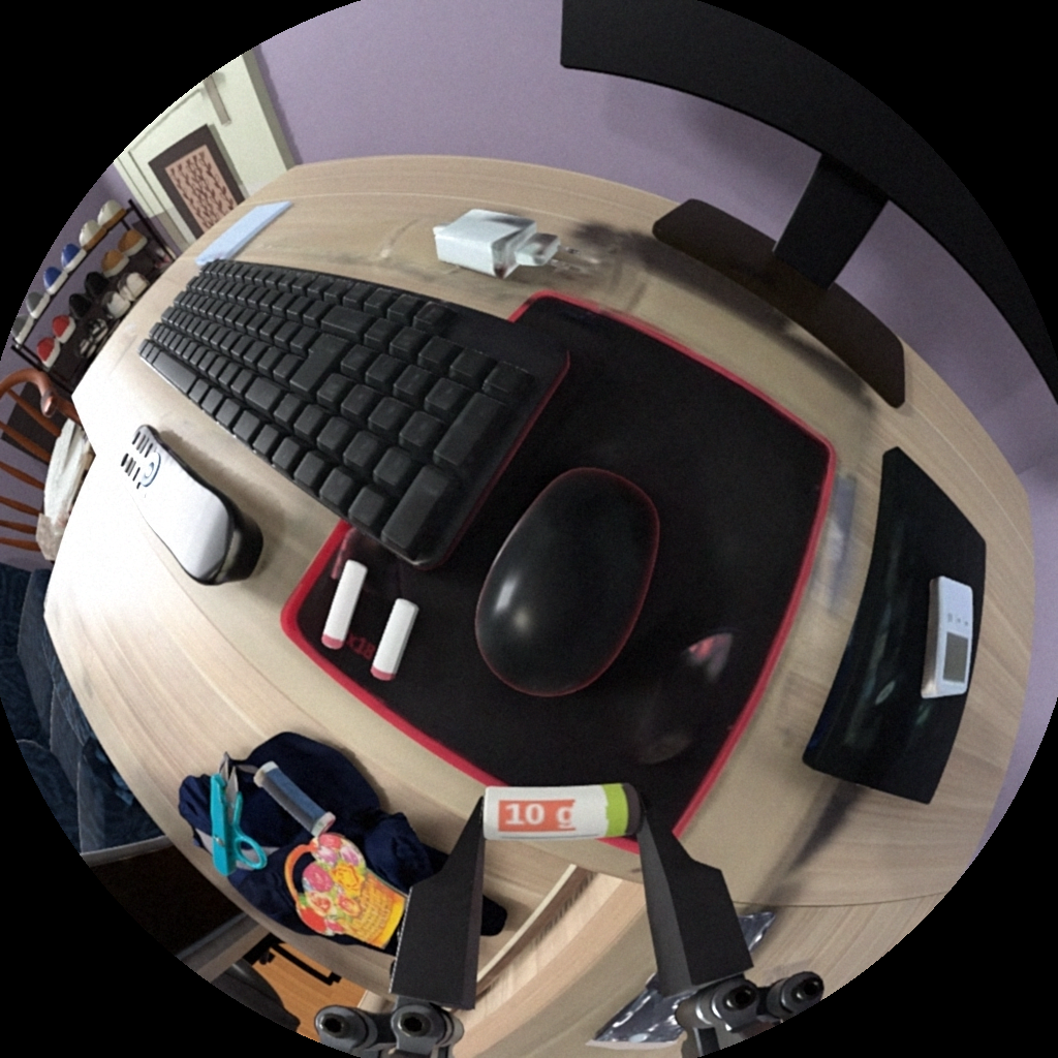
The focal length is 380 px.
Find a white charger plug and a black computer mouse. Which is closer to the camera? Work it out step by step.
White charger plug: pixel (477, 252), depth ≈ 19.5 cm
Black computer mouse: pixel (534, 626), depth ≈ 12.1 cm
Compare the depths: 12.1 < 19.5
Closer to the camera: black computer mouse
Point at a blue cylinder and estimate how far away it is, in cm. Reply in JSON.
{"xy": [320, 819], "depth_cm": 16.3}
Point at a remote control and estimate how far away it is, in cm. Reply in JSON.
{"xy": [201, 521], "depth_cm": 14.3}
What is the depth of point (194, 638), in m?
0.23
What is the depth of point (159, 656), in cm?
22.0
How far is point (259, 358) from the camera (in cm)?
17.2
